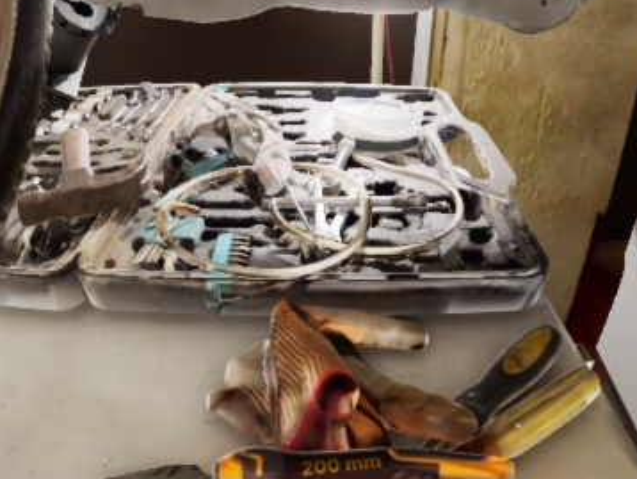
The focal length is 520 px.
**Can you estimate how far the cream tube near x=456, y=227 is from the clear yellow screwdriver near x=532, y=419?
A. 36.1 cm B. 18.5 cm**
B.

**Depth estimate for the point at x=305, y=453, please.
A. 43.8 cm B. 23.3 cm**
B.

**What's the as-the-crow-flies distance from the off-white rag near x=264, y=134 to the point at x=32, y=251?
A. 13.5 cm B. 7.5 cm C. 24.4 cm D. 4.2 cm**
C.

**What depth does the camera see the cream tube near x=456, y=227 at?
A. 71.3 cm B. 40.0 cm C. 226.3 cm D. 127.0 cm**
B.

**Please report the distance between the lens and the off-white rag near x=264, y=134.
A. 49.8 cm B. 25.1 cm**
A.

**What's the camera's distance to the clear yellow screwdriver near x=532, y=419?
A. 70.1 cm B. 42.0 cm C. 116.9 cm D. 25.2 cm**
D.

